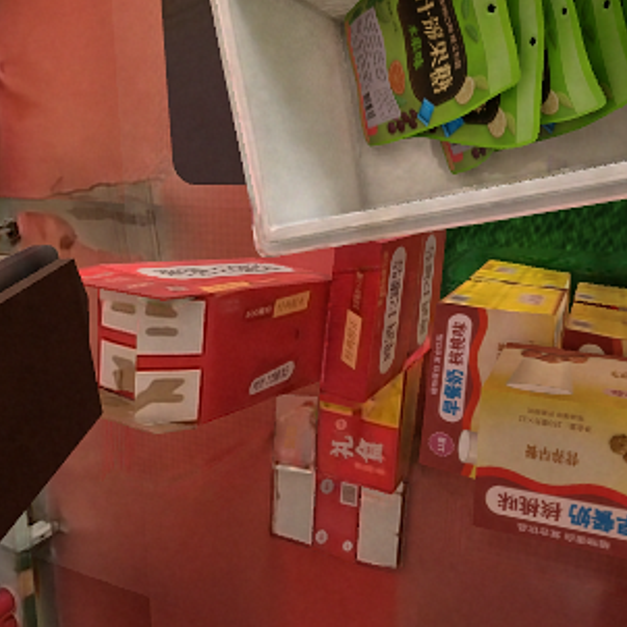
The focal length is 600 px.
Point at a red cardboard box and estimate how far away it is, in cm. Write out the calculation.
Position in the image: (258, 314)
Endpoints: (97, 350), (325, 339)
Size in pixels = sqrt((325 - 97)^2 + (350 - 339)^2) = 228 px
Real size ≈ 33.5 cm
Distance from the camera = focal length * real size / size in pixels = 600 * 33.5 / 228 = 88.2 cm
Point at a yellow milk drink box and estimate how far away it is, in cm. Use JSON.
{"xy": [561, 428], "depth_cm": 67.3}
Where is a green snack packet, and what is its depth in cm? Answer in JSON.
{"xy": [397, 38], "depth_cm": 46.1}
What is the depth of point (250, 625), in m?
1.71
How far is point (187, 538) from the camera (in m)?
1.75
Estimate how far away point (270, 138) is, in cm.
41.7
